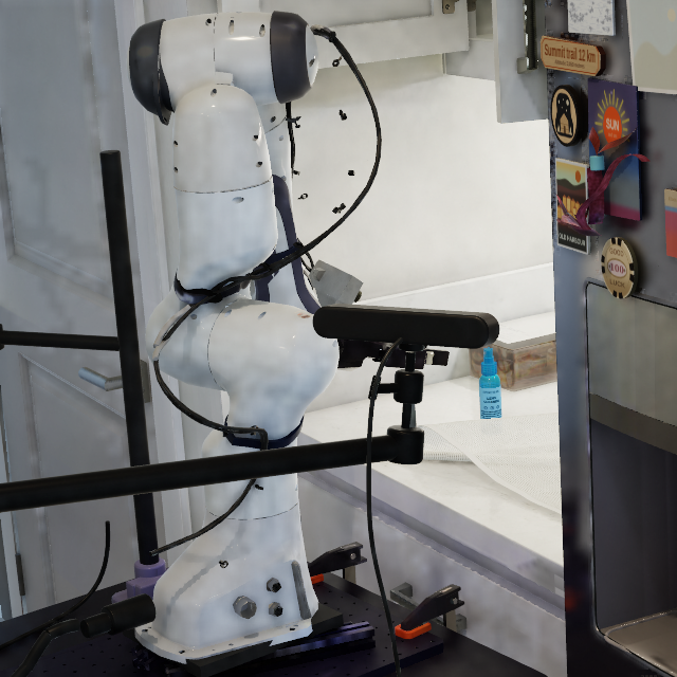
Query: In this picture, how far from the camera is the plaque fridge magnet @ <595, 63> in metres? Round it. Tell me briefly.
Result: 1.8m from the camera.
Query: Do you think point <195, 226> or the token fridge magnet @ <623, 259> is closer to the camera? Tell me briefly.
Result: The nearer one is the token fridge magnet @ <623, 259>.
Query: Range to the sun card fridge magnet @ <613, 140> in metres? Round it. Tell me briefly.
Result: Roughly 1.8m.
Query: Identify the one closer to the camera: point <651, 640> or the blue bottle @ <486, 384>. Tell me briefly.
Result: Point <651, 640> is nearer the lens.
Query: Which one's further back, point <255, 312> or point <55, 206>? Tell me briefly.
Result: Point <55, 206> is the more distant one.
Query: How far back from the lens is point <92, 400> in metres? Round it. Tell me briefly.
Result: 3.3m from the camera.
